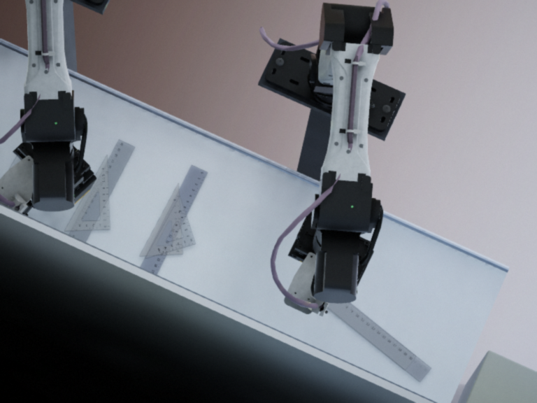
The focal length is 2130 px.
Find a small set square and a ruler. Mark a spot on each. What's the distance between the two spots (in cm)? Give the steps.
Small set square: at (166, 231), depth ≈ 314.8 cm
Ruler: at (194, 181), depth ≈ 317.8 cm
Offset in the image plane ≈ 8.4 cm
Depth offset = 317.8 - 314.8 = 3.0 cm
Total distance = √(offset in the image plane² + depth offset²) = √(8.4² + 3.0²) = 8.9 cm
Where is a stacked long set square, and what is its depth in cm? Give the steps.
Position in the image: (171, 202)
Opposite edges: (142, 256), (178, 189)
Size in pixels = √((178 - 142)² + (256 - 189)²) = 76 px
Physical size ≈ 11.8 cm
Depth = focal length · physical size / size in pixels = 2130 · 11.8 / 76 = 330.7 cm
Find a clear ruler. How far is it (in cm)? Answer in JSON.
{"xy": [119, 160], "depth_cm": 318.1}
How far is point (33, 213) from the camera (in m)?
3.150
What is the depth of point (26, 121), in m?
2.853
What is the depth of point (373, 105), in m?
3.174
